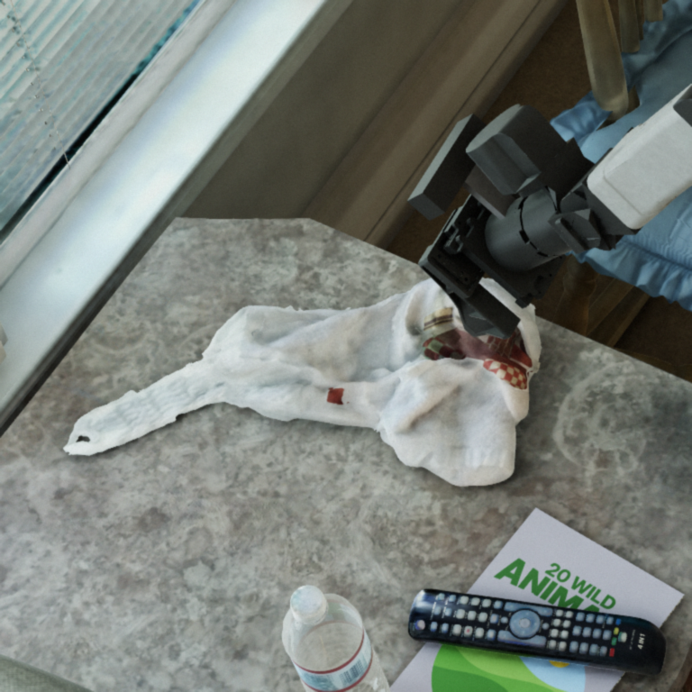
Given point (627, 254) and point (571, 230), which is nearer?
point (571, 230)

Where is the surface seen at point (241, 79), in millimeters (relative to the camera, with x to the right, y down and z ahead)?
(-109, -277, 2436)

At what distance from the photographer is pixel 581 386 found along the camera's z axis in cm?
211.6

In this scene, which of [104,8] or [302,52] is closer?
[104,8]

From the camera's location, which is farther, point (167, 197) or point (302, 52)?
point (302, 52)

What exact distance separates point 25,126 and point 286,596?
20.00 inches

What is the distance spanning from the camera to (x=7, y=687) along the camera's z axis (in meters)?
1.858

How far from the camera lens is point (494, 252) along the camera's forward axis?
192.8cm

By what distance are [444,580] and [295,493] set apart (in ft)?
0.537

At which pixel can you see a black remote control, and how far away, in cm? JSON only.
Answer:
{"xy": [483, 628], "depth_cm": 195.4}

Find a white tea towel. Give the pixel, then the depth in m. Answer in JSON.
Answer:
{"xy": [414, 393], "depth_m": 2.085}

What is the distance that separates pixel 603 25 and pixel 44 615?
81.5 centimetres

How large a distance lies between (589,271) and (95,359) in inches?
22.07

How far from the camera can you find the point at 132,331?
221.2cm

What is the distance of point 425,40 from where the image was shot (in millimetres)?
2883

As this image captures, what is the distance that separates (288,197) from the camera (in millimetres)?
2723

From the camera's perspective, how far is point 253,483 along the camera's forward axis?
2097 mm

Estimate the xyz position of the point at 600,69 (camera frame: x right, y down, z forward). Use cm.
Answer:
(25.8, -28.0, 237.8)

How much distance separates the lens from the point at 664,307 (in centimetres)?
285.9
